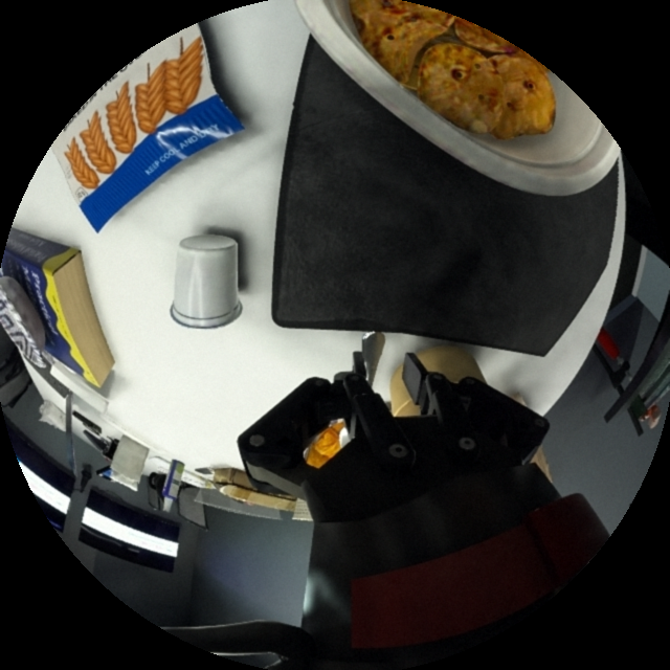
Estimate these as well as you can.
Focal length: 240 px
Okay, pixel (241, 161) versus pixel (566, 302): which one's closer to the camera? Pixel (241, 161).
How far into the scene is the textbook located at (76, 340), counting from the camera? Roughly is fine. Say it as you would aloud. Fourteen centimetres.
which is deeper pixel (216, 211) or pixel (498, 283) Pixel (498, 283).
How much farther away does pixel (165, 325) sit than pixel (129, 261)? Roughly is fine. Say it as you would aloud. Five centimetres.
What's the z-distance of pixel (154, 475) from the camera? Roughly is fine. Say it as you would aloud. One hundred six centimetres.
